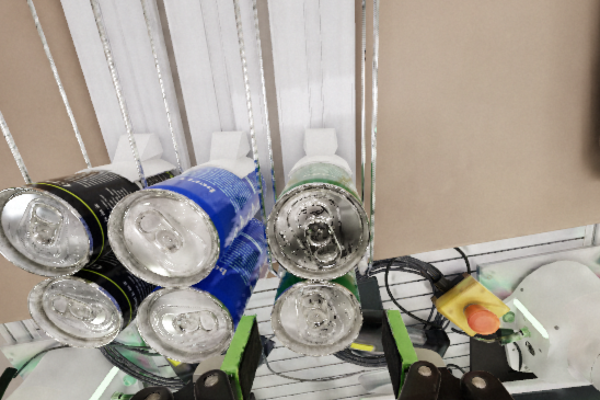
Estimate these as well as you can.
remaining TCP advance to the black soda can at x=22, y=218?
2.2 cm
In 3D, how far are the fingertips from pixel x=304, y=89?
18.5 cm
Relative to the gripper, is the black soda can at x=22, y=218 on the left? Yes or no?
yes
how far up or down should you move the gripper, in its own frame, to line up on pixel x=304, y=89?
up by 12.8 cm
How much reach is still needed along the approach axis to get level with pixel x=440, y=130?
14.5 cm
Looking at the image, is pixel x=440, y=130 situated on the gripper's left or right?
right
